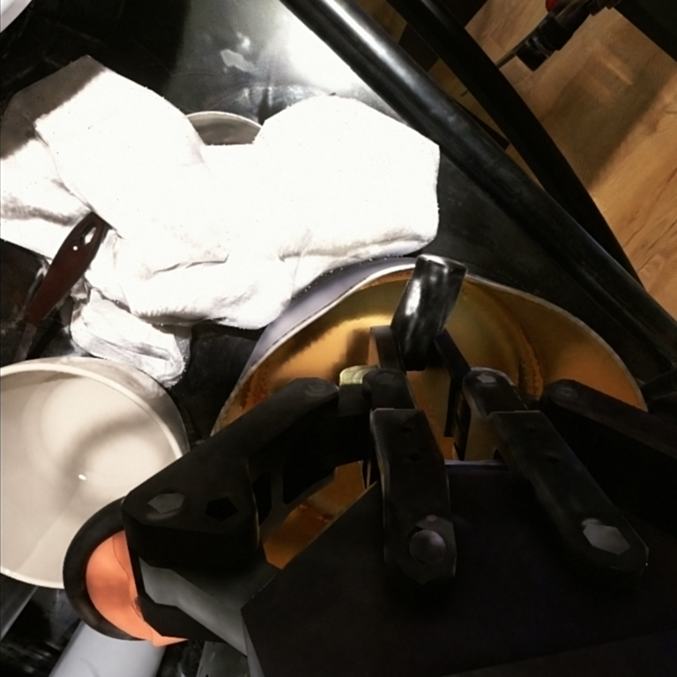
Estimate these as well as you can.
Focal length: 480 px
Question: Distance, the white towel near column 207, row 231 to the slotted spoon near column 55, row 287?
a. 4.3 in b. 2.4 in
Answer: a

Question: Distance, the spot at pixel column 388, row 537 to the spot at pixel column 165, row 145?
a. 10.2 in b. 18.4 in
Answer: a

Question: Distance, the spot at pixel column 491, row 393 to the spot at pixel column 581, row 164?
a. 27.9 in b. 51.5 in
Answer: b

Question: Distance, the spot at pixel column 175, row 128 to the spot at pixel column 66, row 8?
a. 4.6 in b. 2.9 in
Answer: a

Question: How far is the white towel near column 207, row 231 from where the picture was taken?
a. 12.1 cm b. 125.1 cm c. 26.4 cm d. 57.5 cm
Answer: c

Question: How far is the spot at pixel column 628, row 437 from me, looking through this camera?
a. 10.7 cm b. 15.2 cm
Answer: a

